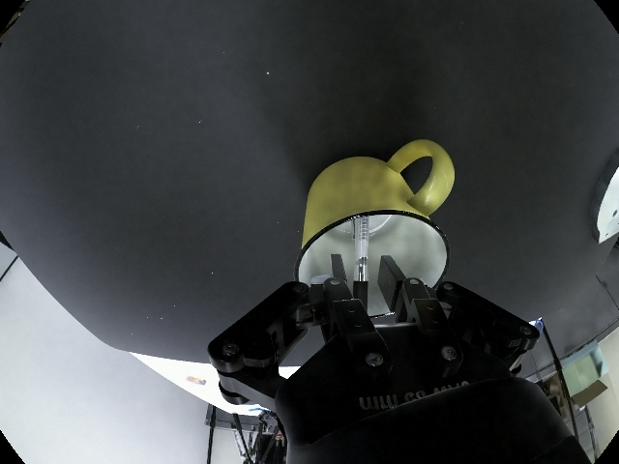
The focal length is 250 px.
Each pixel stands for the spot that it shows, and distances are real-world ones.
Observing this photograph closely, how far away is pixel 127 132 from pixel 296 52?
159mm

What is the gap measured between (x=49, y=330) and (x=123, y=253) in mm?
1210

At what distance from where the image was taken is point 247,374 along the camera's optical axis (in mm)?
73

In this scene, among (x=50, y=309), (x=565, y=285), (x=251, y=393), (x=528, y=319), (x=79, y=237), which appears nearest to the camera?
(x=251, y=393)

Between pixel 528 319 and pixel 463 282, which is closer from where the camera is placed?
pixel 463 282

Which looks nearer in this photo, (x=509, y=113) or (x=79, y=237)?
(x=509, y=113)

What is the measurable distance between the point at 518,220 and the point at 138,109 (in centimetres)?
39.4

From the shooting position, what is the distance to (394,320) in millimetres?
338

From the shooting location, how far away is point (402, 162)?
0.545 feet

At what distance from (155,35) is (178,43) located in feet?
0.076

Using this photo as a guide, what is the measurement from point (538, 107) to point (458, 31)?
4.14 inches

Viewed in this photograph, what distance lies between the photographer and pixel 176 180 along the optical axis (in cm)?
20.3

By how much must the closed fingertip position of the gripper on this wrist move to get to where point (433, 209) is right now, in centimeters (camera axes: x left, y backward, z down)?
(-3.4, 4.1, -3.8)

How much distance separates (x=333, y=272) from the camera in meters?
0.139

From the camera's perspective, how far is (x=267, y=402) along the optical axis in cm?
6.9

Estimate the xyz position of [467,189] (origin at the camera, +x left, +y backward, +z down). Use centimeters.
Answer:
(-14.6, -20.0, -3.9)

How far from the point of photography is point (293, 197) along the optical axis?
0.214m

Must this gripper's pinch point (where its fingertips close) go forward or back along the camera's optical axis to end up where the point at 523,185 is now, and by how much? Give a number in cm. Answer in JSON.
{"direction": "forward", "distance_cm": 2.2}

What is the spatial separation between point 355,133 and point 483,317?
14.7cm

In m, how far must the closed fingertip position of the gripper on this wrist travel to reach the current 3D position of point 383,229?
0.067

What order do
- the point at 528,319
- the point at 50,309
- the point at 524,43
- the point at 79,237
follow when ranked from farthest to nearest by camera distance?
1. the point at 50,309
2. the point at 528,319
3. the point at 79,237
4. the point at 524,43

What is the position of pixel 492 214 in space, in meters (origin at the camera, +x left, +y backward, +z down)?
(-0.191, -0.215, -0.019)

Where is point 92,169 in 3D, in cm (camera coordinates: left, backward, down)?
(22.8, -19.1, -6.6)

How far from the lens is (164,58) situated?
13.5 cm

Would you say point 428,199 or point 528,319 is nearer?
point 428,199

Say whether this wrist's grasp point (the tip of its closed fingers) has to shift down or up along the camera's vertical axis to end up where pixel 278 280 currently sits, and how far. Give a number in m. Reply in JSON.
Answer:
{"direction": "down", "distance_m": 0.031}

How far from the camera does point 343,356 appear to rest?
0.077m
